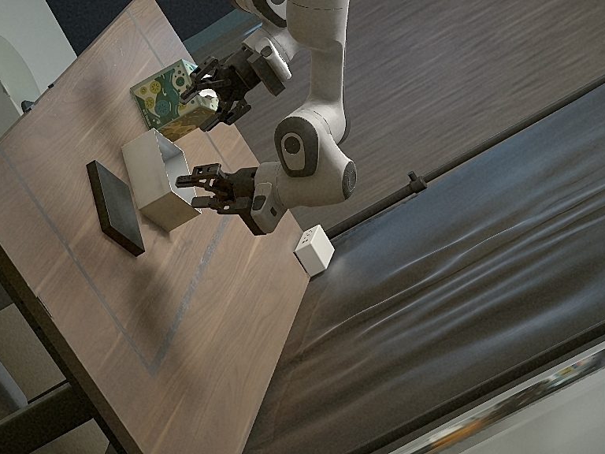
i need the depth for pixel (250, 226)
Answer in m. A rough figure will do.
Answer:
approx. 4.0 metres
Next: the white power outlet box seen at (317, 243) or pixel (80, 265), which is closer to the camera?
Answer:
pixel (80, 265)
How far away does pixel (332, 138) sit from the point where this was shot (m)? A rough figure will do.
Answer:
approx. 4.0 metres
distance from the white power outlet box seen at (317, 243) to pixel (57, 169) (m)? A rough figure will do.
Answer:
approx. 1.1 metres
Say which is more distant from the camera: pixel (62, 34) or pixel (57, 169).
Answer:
pixel (62, 34)
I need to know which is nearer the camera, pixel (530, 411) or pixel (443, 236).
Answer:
pixel (443, 236)
